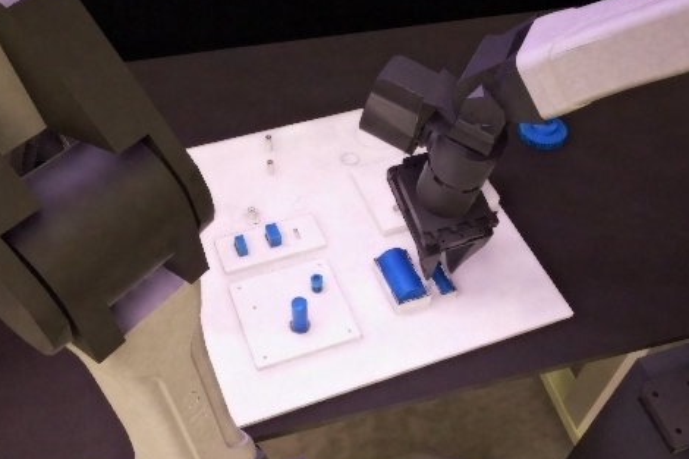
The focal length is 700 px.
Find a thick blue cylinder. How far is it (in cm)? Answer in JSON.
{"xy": [409, 279], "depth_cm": 72.3}
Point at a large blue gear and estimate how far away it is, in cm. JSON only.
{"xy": [559, 129], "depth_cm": 91.7}
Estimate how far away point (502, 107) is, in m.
0.521
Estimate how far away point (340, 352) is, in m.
0.705
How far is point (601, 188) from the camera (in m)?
0.871
